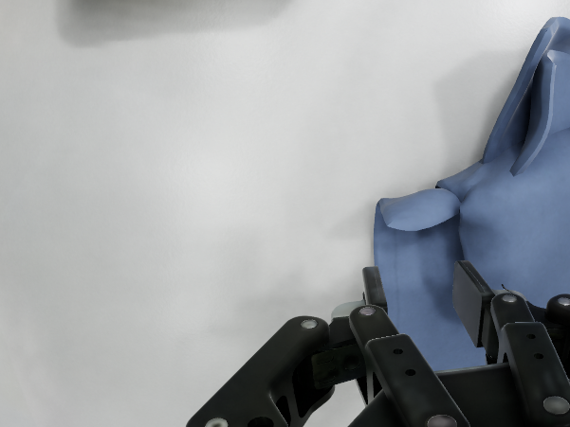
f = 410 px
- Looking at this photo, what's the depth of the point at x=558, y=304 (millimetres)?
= 107
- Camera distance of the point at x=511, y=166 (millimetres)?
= 170
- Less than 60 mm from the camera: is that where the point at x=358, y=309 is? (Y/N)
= N.
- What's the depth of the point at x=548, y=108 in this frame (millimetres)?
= 144
